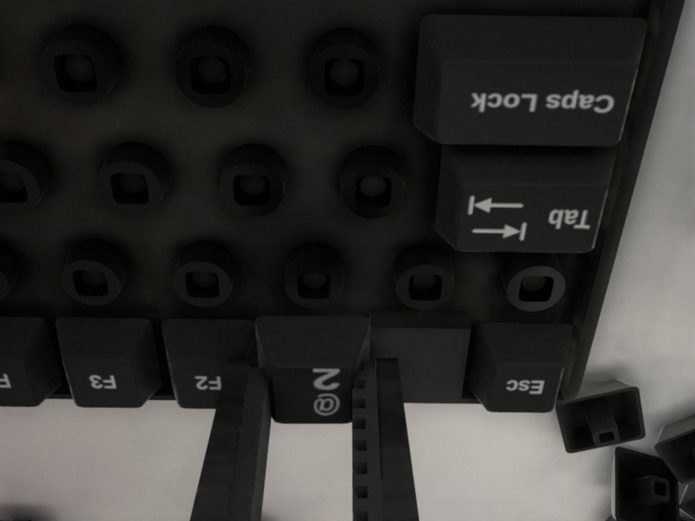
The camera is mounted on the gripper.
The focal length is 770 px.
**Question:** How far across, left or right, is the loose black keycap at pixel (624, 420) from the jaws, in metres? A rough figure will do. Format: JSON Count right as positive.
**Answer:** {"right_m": 0.07}

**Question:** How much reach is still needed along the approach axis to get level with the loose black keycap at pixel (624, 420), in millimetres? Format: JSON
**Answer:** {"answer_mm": 33}

